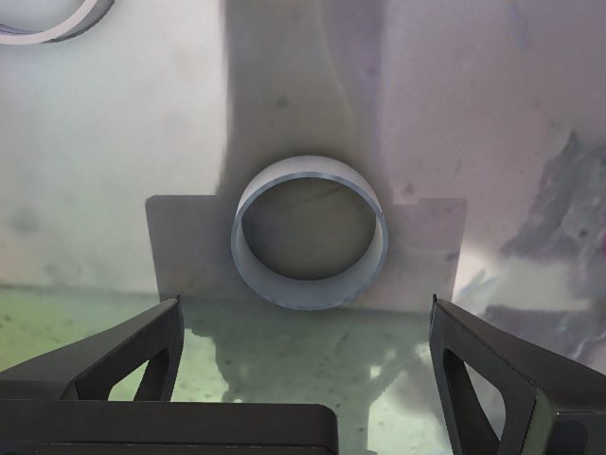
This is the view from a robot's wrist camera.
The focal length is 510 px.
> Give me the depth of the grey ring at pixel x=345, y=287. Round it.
around 21 cm
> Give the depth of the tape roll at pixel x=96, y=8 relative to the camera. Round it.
around 16 cm
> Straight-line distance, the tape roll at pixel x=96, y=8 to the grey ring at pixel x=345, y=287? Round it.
around 14 cm
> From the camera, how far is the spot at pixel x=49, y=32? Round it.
around 16 cm
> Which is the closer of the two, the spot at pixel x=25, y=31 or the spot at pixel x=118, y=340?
the spot at pixel x=118, y=340
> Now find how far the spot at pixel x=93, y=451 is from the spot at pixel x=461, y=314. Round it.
around 10 cm
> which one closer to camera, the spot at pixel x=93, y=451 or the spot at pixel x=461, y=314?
the spot at pixel x=93, y=451
